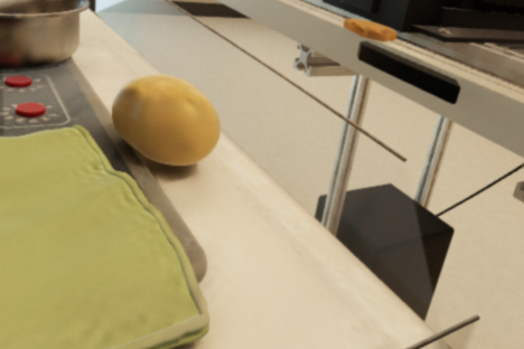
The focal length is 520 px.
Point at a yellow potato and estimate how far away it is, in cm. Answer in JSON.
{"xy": [180, 119], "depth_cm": 18.9}
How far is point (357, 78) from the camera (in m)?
0.744
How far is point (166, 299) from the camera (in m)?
0.126
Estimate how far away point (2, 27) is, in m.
0.253
